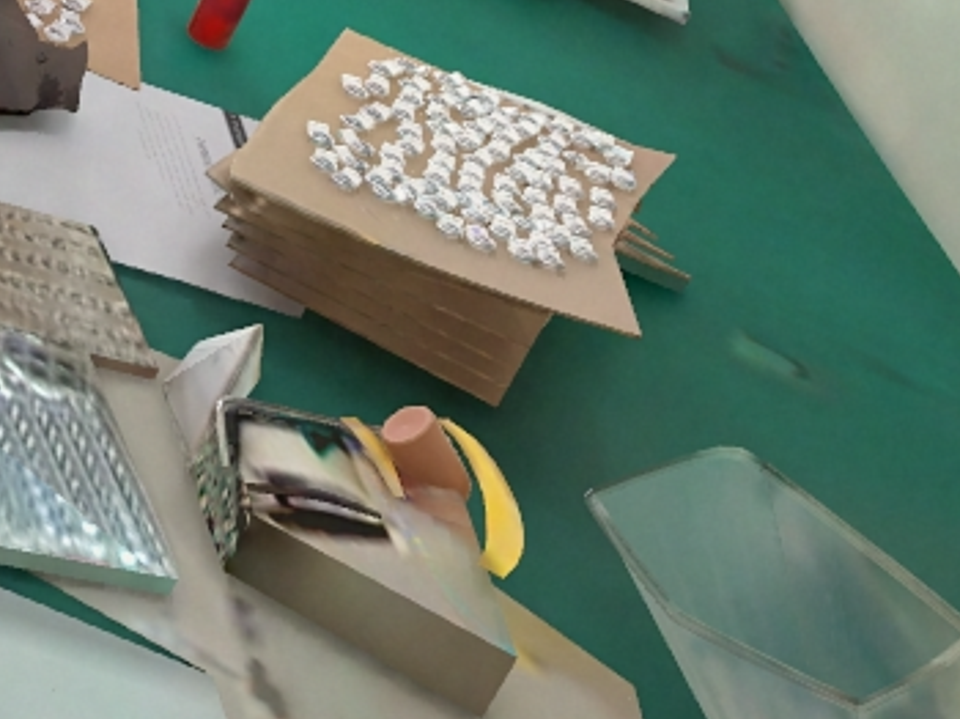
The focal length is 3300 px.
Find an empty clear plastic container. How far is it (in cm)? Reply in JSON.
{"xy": [835, 607], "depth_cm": 220.6}
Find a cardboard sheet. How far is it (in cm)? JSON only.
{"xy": [360, 218], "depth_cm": 233.9}
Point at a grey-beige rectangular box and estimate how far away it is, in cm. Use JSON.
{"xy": [316, 531], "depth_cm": 205.6}
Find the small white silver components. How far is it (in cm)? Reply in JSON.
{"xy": [437, 122], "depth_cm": 257.0}
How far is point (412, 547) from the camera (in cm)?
208.0
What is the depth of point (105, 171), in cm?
248.0
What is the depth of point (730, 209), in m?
2.955
